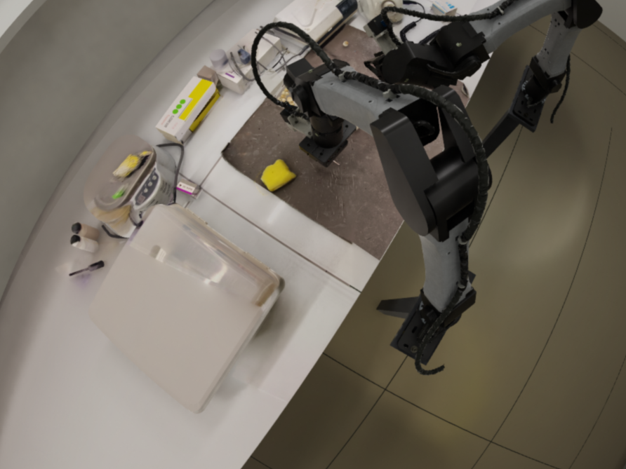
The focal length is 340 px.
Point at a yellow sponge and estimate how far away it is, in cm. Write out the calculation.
Location: (271, 174)
Opposite edges: (265, 183), (288, 167)
Span in pixels = sqrt((288 - 265)^2 + (183 - 167)^2) = 28 px
Actual span: about 6.1 cm
Distance = focal length * actual span / span in pixels = 340 * 6.1 / 28 = 74.1 cm
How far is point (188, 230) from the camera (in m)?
0.566
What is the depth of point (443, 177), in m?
0.310
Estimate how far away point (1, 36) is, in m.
0.294
